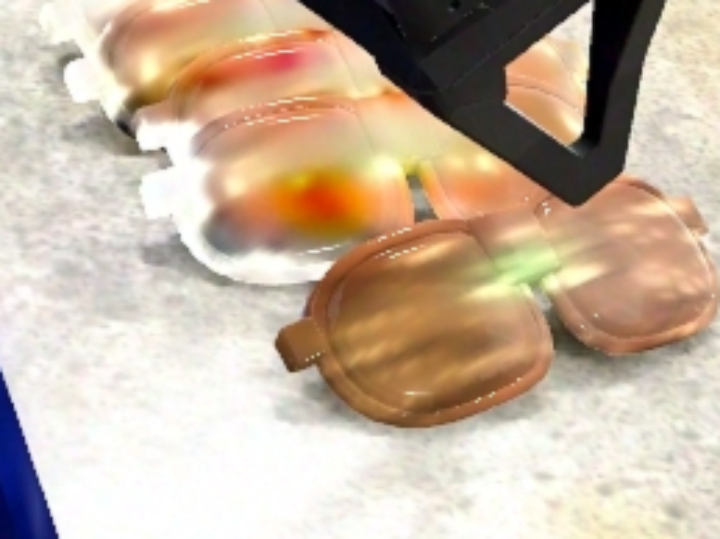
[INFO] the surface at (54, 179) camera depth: 72.5 cm
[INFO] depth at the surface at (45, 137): 74.2 cm
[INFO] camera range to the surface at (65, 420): 63.8 cm
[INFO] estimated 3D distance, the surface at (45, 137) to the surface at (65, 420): 12.5 cm
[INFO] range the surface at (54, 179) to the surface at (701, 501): 19.1 cm
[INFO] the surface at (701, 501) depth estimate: 63.5 cm
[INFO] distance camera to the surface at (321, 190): 69.9 cm
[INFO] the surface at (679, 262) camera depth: 69.4 cm
